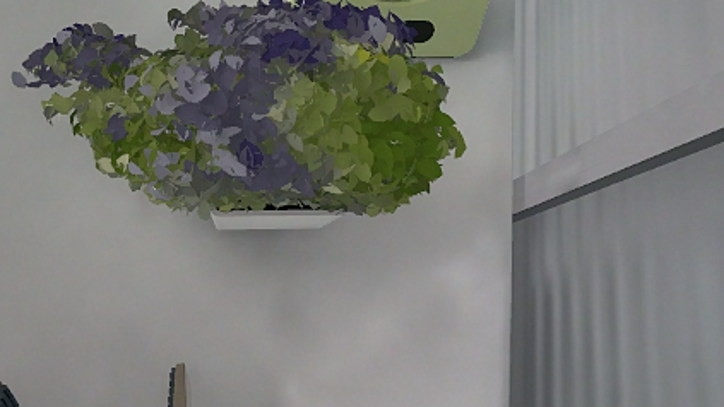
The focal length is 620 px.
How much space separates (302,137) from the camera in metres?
0.264

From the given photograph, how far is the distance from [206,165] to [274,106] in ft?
0.136

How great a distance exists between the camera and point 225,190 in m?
0.276

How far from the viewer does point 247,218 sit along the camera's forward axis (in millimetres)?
331

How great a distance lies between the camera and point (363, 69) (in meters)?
0.266

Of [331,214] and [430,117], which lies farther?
[331,214]

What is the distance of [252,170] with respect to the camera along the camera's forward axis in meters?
0.259

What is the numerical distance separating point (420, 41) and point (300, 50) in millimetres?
194

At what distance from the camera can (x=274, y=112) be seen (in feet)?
0.858

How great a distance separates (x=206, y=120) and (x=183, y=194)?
40 mm

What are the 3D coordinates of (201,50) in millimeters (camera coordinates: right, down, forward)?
(-75, -72, 278)

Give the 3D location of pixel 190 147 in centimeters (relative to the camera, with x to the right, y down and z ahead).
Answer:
(-7.9, -2.6, 27.6)

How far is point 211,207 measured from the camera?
292mm

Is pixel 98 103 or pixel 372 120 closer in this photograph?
pixel 372 120

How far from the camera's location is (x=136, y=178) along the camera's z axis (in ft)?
0.973

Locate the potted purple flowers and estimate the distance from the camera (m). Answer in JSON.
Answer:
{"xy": [353, 117], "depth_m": 0.269}

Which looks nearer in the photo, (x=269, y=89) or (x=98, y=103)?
(x=269, y=89)

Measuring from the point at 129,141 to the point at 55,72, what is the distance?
0.055 metres
